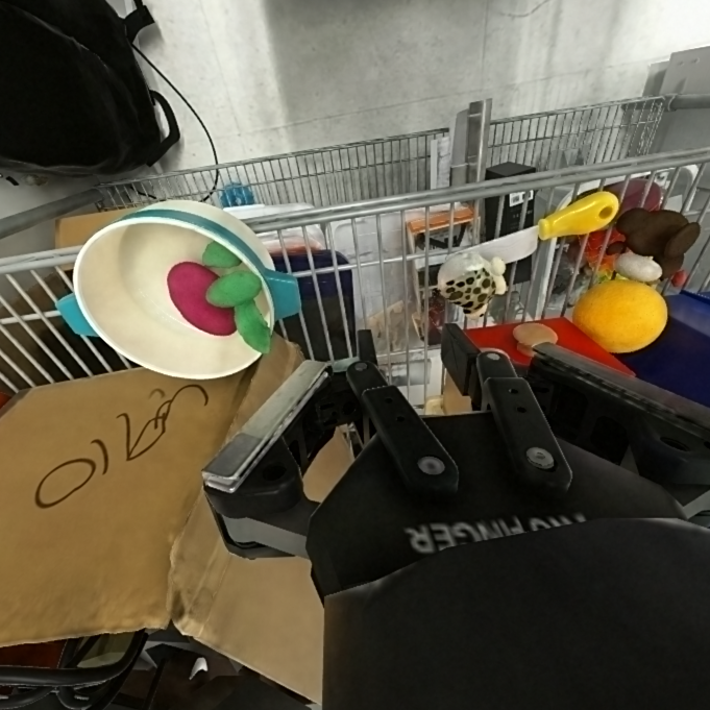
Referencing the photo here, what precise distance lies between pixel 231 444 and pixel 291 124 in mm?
945

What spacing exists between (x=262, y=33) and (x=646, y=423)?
99.1cm

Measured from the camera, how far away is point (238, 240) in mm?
202

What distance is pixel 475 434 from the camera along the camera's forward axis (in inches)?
3.58

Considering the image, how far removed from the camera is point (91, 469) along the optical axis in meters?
0.220

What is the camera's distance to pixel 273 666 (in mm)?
237

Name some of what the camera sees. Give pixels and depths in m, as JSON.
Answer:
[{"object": "spotted turtle toy", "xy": [468, 274], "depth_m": 0.255}, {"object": "dark brown plush toy", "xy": [663, 230], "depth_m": 0.250}, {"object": "yellow knife", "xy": [595, 214], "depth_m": 0.244}, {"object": "orange ball", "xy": [608, 314], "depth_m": 0.269}]

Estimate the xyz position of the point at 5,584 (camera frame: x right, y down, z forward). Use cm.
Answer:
(-18.6, 12.1, 17.0)

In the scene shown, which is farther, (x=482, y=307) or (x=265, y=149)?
(x=265, y=149)

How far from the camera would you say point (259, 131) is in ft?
2.606

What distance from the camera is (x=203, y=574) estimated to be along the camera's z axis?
0.168m

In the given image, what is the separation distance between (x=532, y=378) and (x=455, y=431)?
4.8 centimetres

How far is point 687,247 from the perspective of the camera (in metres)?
0.241

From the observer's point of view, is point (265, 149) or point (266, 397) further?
point (265, 149)

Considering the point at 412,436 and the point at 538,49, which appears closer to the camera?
the point at 412,436

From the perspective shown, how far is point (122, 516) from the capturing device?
19.0 centimetres

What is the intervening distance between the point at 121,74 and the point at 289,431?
93.5cm

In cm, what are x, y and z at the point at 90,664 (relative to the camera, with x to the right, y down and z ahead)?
(-17.2, 20.0, 20.9)
